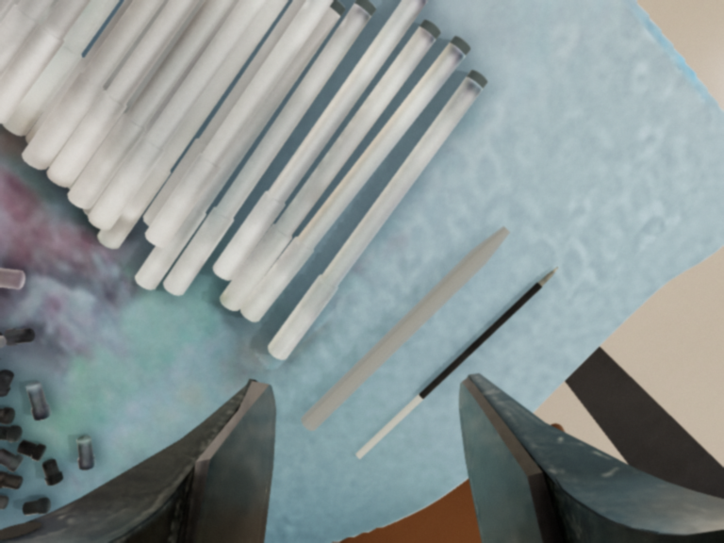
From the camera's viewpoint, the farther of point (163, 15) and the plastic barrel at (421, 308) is the plastic barrel at (421, 308).
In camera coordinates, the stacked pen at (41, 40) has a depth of 23 cm.
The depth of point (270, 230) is 26 cm.
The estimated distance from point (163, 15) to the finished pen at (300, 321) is 13 cm.
